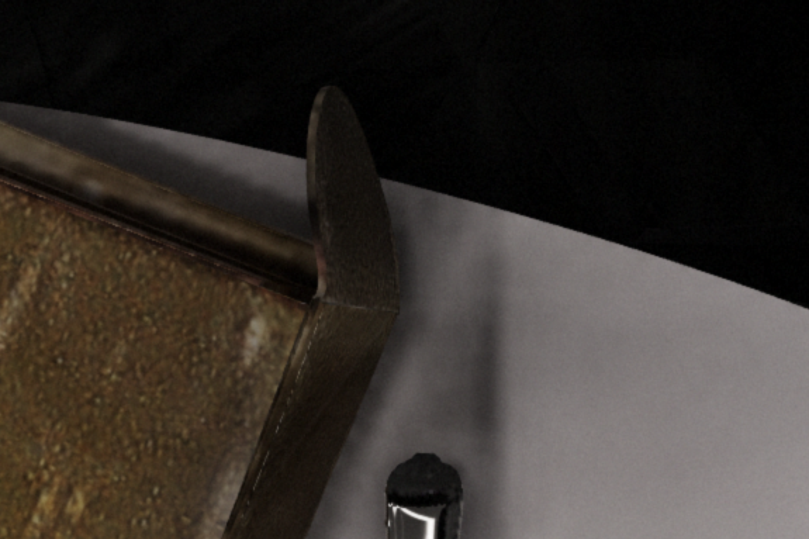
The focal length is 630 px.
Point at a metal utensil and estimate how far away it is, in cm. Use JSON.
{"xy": [411, 531], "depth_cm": 15.6}
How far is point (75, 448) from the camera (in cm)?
9.7
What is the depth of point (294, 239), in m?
0.115
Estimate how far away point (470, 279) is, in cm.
16.1
